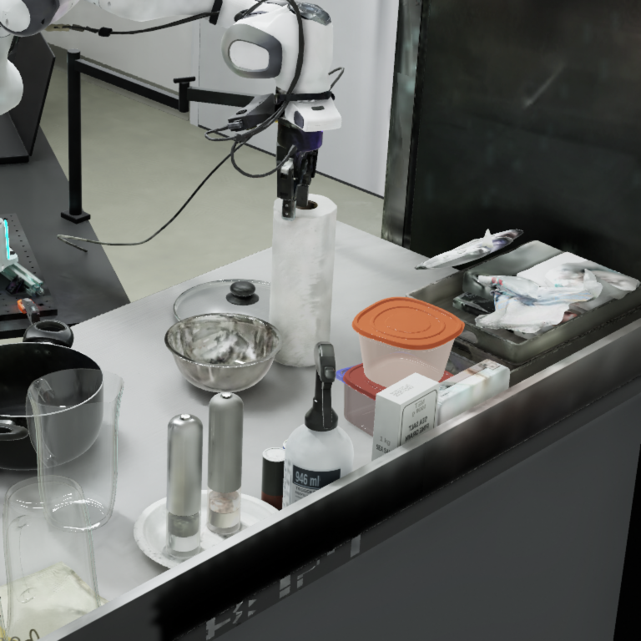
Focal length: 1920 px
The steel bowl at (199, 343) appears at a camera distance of 3.29 m.
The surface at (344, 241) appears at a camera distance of 3.78 m.
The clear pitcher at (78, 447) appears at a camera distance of 2.72 m.
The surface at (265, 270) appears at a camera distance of 3.64 m.
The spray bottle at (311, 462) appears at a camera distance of 2.77 m.
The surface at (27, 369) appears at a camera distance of 3.13 m.
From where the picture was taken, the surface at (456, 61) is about 3.62 m away.
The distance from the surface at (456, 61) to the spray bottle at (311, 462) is 1.13 m.
